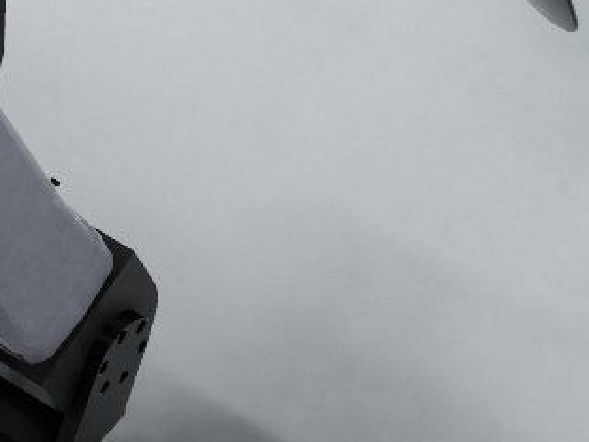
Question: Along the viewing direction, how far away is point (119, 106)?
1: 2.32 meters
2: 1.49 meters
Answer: 2

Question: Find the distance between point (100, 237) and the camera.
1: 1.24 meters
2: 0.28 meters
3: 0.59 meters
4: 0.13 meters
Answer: 1

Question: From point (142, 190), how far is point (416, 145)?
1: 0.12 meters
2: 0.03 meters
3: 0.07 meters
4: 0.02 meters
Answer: 1

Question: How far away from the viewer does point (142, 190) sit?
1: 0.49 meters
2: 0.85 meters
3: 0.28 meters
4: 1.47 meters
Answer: 4

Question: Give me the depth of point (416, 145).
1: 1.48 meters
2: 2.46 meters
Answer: 1

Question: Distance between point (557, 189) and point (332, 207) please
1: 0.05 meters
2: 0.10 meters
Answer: 2

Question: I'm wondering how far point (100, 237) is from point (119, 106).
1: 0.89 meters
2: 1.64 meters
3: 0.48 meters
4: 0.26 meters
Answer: 4

